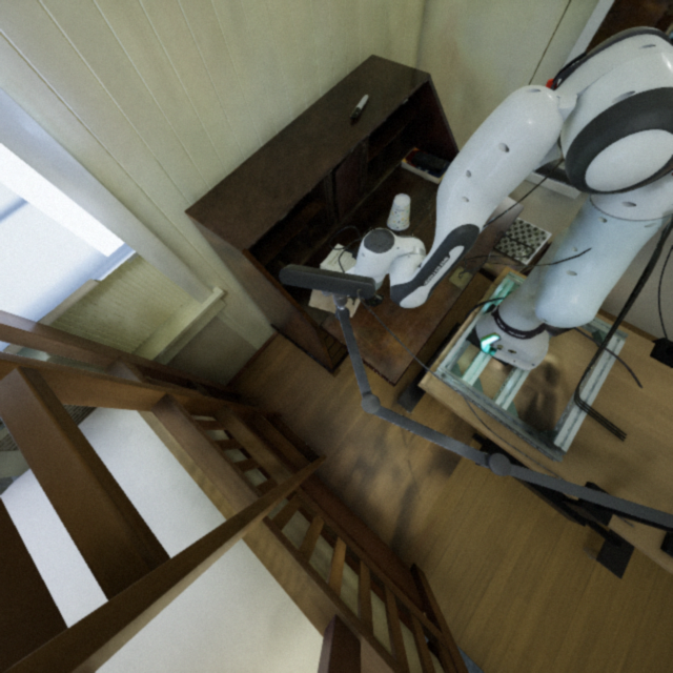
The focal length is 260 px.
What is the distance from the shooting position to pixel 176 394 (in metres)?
0.68

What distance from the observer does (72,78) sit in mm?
514

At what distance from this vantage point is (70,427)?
34.3 cm

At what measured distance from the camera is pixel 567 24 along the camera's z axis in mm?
944

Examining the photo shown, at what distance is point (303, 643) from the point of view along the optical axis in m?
0.61

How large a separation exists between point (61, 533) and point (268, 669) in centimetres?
67.5

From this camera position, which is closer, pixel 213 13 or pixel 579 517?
pixel 213 13

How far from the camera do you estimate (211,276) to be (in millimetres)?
1078

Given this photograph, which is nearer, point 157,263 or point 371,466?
point 157,263

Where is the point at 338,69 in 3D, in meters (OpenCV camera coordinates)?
(0.006, -1.026, 0.983)

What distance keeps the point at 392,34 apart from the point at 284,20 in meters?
0.64

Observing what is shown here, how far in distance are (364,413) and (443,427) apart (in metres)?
0.47

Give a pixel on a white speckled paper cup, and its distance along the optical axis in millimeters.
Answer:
[396,222], 1002 millimeters

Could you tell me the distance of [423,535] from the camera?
134.3 centimetres

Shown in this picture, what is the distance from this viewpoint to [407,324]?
3.048ft

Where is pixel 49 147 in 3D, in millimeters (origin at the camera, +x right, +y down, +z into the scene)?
(-597, -393, 531)

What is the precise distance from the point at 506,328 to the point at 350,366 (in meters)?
1.05

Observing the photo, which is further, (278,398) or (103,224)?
(278,398)
